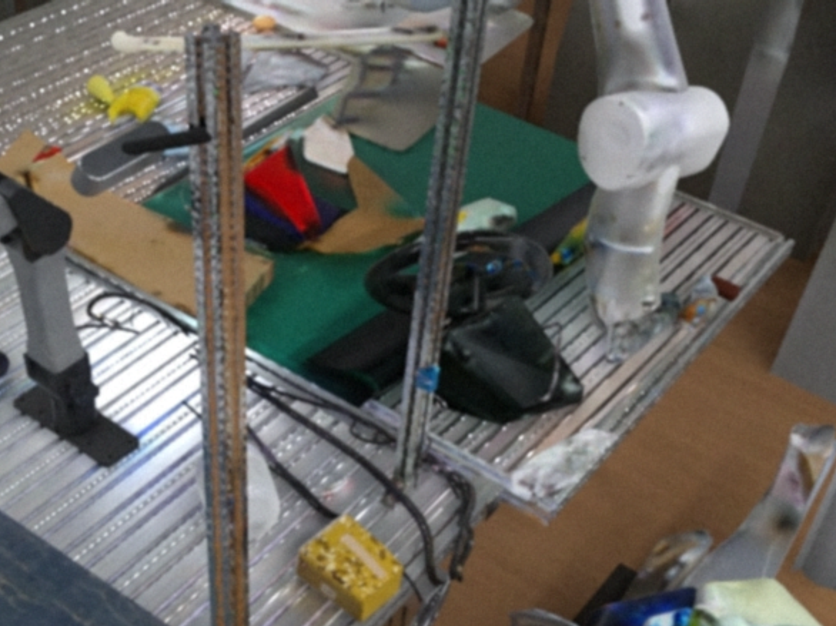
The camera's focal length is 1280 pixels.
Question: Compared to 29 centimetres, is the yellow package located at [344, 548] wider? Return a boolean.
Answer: false

